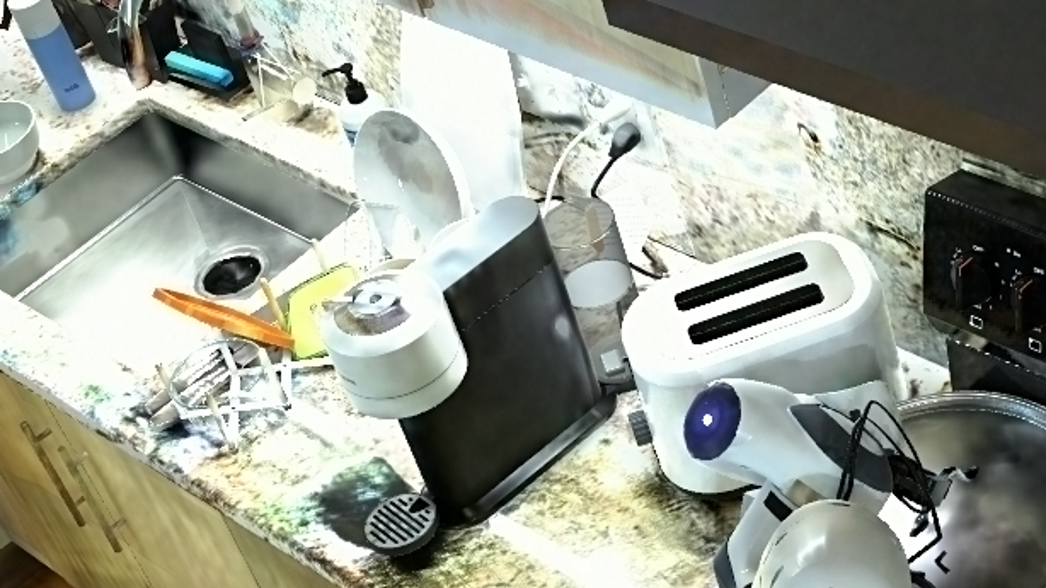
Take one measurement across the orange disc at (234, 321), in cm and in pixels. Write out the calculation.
True size ≈ 18.1 cm
Opposite edges: (153, 294), (296, 342)
Size in the image = √((296 - 153)² + (342 - 294)²) = 151 px
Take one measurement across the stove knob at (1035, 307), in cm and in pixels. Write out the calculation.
True size ≈ 5.1 cm
Opposite edges: (1029, 276), (1039, 327)
Size in the image = √((1039 - 1029)² + (327 - 276)²) = 52 px
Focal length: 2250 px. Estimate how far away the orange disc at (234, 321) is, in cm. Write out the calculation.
Distance from the camera = focal length × true size / size in the image = 2250 × 18.1 / 151 = 269.7 cm
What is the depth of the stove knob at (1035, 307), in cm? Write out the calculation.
Distance from the camera = focal length × true size / size in the image = 2250 × 5.1 / 52 = 220.7 cm
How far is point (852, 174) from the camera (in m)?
2.414
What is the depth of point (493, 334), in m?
2.437
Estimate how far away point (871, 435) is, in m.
1.913
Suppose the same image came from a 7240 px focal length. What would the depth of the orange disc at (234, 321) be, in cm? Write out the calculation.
Distance from the camera = focal length × true size / size in the image = 7240 × 18.1 / 151 = 867.8 cm
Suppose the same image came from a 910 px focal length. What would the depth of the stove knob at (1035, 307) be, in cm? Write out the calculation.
Distance from the camera = focal length × true size / size in the image = 910 × 5.1 / 52 = 89.2 cm
